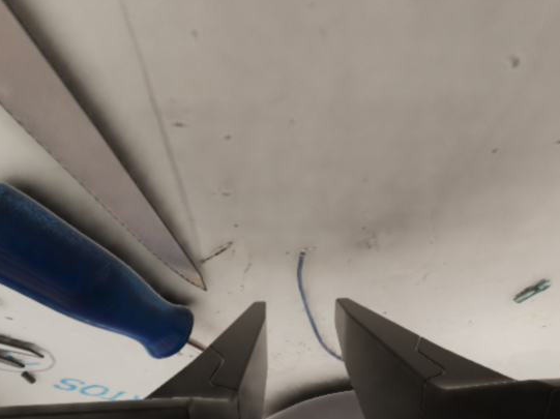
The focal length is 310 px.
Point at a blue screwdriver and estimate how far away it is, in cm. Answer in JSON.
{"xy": [4, 243], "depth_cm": 8.1}
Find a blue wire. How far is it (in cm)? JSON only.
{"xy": [319, 337], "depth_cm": 16.2}
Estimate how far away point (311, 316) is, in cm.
14.7
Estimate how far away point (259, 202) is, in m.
0.102
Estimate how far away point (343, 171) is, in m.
0.095
